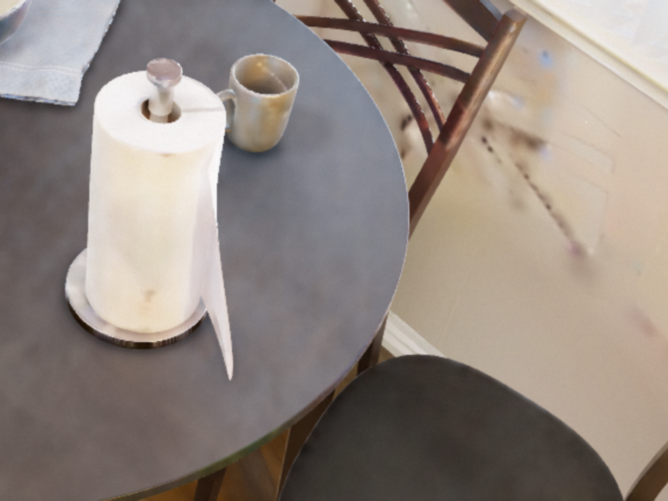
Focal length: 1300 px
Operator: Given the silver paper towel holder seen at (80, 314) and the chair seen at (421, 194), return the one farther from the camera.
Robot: The chair.
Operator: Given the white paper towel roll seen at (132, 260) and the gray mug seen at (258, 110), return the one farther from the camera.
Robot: The gray mug.
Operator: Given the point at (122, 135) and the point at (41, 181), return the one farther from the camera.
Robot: The point at (41, 181).
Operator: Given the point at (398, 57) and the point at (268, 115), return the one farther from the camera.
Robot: The point at (398, 57).
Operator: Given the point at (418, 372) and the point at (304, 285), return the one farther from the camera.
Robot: The point at (418, 372).
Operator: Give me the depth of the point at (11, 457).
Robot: 1.32 m.
